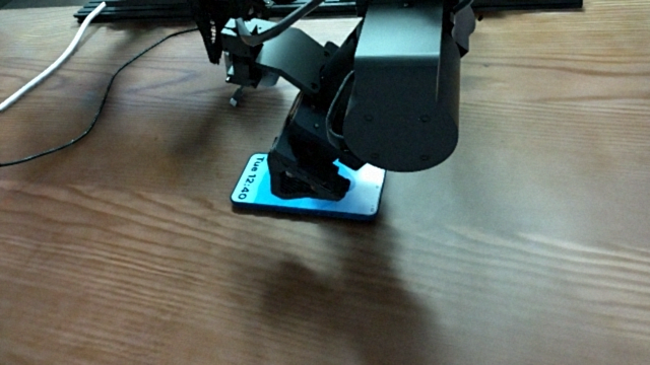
viewer distance to the white cord at pixel 80,31: 0.735 m
the point at 316,62 z-depth: 0.303 m
the point at 606,71 depth estimate: 0.466 m
distance between the point at 72,164 and the white cord at pixel 80,31: 0.358 m
nearest to cam (the point at 178,364|the point at 72,164): the point at 178,364
the point at 575,80 z-depth: 0.464 m
